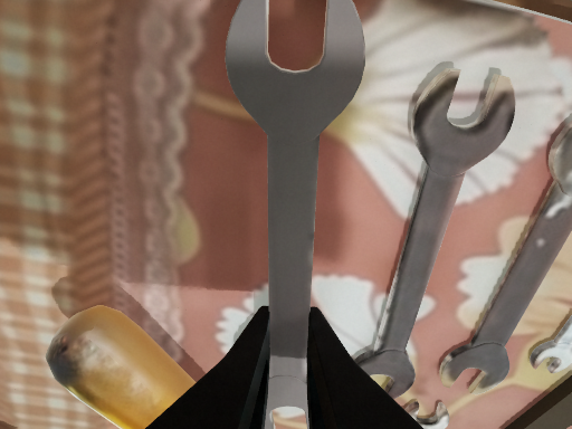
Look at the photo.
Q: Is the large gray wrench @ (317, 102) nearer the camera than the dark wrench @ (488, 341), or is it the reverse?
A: large gray wrench
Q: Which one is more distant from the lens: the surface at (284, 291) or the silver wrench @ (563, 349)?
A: silver wrench @ (563, 349)
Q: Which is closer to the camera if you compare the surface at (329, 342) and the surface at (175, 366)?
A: surface at (329, 342)
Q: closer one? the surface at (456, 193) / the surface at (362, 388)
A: surface at (362, 388)
